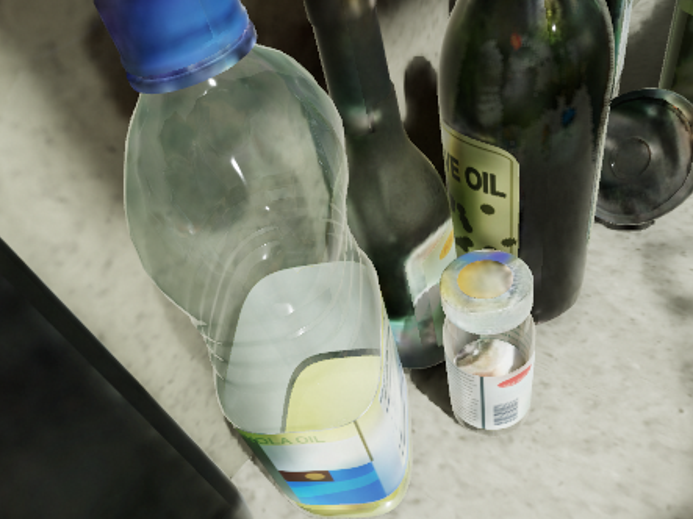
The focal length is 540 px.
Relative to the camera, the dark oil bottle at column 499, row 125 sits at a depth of 26.5 cm.
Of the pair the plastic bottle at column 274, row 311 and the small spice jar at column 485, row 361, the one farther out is the small spice jar.
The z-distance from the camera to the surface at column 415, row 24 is 34.6 cm.
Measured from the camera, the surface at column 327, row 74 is 24.8 cm away.
